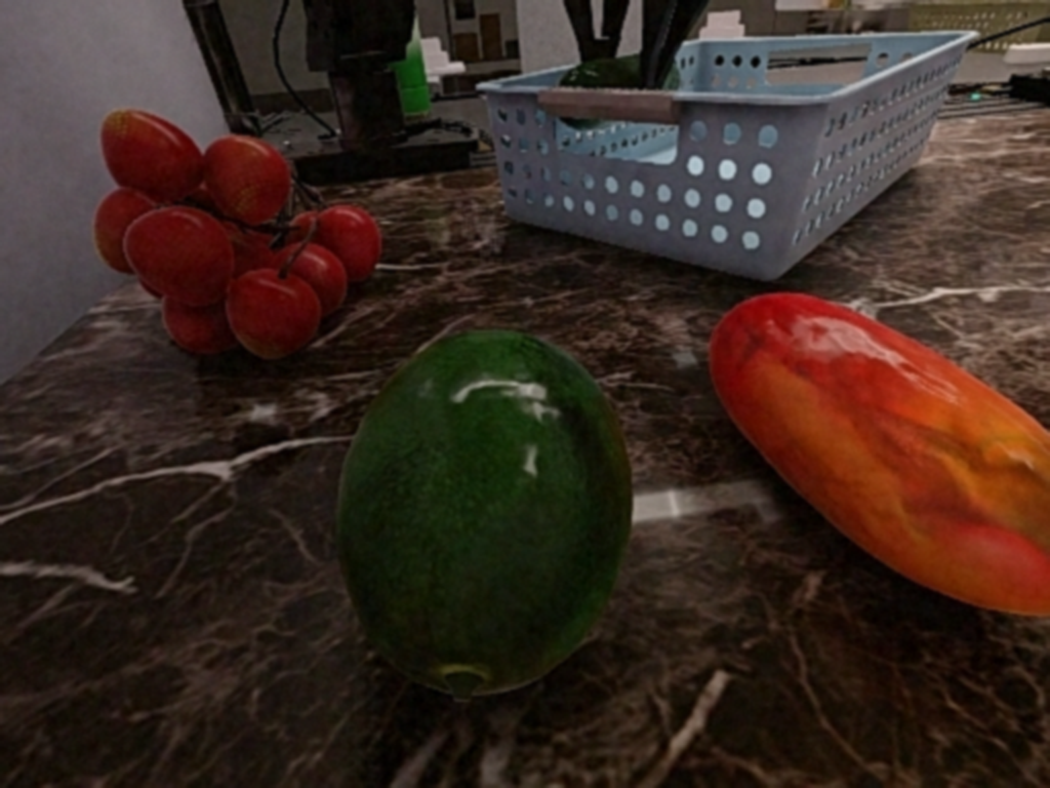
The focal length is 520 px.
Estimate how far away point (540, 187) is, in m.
0.327
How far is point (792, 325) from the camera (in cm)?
14.5
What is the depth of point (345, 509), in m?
0.096
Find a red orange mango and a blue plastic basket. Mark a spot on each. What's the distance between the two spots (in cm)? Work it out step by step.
Red orange mango: at (854, 436), depth ≈ 12.0 cm
Blue plastic basket: at (798, 187), depth ≈ 22.8 cm
Gap across the image ≈ 11.0 cm
Depth gap = 22.8 − 12.0 = 10.8 cm
Straight-line distance = √(gap across the image² + depth gap²) = √(11.0² + 10.8²) = 15.4 cm
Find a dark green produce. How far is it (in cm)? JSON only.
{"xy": [441, 511], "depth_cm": 8.4}
